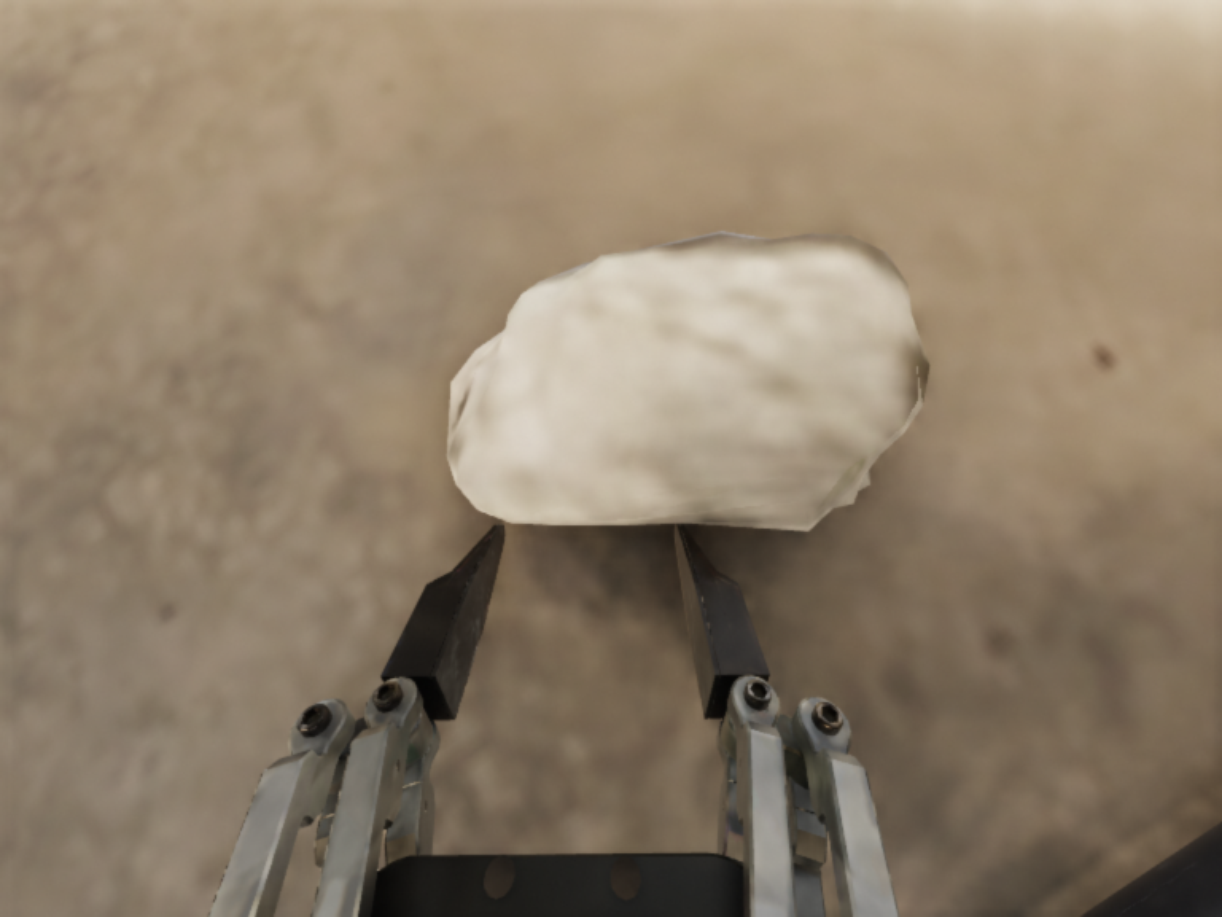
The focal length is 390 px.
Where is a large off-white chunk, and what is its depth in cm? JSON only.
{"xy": [783, 440], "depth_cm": 10.5}
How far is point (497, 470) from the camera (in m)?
0.116
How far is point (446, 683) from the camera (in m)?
0.092
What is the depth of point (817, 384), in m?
0.108
